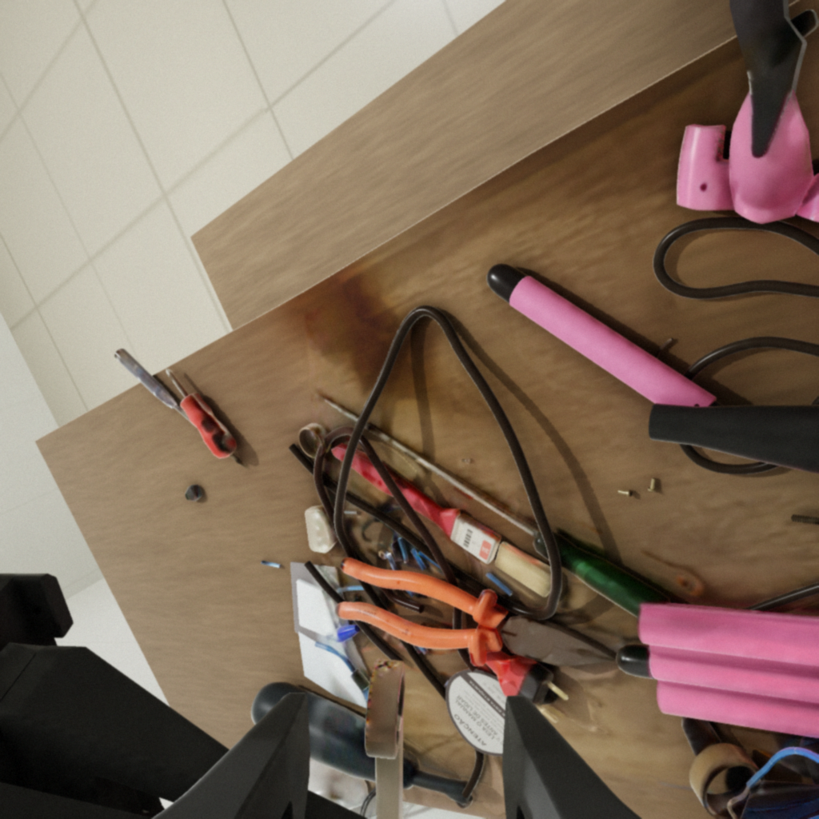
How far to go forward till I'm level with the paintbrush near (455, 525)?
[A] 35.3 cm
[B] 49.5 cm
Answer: [A]
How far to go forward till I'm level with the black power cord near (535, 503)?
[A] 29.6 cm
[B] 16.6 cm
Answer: [A]
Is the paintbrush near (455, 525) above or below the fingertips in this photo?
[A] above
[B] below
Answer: [A]
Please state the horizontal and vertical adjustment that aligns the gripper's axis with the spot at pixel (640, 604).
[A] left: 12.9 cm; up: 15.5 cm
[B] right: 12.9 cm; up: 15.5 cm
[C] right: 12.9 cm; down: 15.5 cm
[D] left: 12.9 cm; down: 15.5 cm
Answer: [C]
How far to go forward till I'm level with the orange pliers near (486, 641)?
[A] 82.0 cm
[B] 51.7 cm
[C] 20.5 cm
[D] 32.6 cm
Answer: [D]
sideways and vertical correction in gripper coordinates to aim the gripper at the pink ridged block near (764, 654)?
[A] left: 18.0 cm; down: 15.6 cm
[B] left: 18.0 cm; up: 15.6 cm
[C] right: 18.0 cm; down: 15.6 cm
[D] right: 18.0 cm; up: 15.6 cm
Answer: [C]
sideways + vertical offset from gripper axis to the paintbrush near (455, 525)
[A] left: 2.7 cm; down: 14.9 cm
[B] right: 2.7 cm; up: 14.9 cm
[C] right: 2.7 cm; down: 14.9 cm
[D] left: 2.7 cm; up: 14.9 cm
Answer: [C]
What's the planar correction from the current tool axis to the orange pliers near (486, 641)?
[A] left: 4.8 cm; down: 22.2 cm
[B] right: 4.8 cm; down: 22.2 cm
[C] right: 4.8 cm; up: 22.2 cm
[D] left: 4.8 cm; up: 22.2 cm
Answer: [B]
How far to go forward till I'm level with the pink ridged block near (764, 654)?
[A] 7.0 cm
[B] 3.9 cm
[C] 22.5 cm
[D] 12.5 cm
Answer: [C]
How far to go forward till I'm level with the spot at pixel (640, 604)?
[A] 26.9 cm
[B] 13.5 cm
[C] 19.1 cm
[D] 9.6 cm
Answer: [A]
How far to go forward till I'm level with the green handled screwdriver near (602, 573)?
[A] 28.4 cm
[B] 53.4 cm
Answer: [A]
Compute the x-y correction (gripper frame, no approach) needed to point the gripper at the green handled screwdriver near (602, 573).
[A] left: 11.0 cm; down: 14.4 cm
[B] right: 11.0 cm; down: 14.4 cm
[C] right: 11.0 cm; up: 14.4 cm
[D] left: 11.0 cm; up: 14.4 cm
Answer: [B]
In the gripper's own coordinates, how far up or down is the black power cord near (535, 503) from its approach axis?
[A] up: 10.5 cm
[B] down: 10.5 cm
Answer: [B]
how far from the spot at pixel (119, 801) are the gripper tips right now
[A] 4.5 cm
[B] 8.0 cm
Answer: [B]
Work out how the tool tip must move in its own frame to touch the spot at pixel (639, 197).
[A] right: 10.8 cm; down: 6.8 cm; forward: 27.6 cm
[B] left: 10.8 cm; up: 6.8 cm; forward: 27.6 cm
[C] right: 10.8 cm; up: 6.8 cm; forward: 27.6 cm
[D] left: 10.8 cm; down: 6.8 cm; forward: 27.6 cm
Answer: [C]
